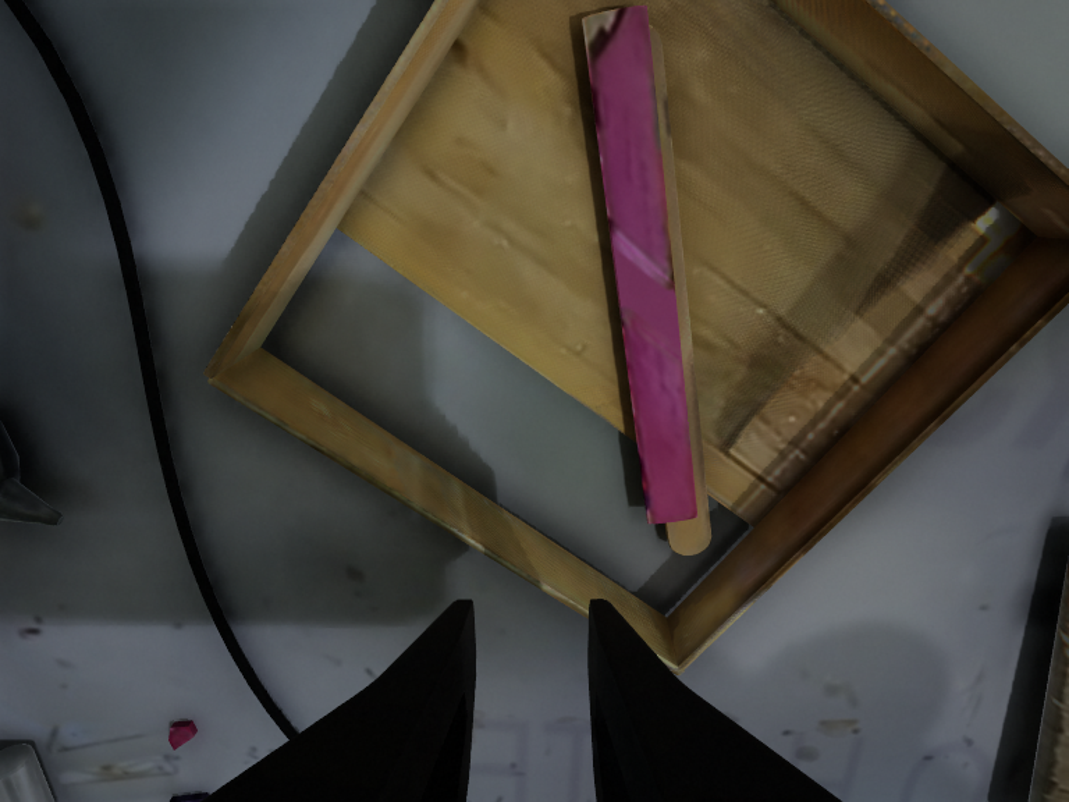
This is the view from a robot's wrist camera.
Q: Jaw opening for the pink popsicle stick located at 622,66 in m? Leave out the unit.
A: 0.010
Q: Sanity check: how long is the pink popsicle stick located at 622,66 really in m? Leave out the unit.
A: 0.093
